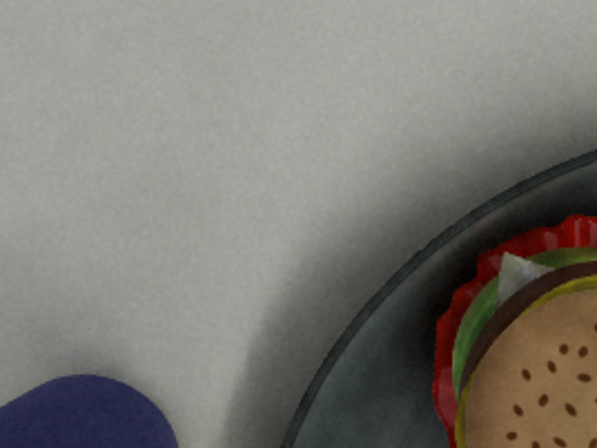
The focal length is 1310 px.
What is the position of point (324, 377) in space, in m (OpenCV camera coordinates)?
(0.006, 0.037, 0.324)

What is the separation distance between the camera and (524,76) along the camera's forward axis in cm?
34.0

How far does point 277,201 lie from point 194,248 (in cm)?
2.6

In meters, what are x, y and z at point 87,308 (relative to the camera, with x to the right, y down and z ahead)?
(-0.057, 0.023, 0.364)

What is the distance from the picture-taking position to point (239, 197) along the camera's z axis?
35.3 centimetres

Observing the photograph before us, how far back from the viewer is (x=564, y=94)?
1.117 feet

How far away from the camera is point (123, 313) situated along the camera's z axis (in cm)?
36.4

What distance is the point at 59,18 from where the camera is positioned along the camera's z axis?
0.344 metres

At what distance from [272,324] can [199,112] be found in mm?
62

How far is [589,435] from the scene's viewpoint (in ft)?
0.930

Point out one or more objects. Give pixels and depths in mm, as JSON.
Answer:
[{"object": "toy hamburger", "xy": [569, 375], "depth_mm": 283}]

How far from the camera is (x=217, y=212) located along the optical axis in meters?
0.355

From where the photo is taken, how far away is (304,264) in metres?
0.357
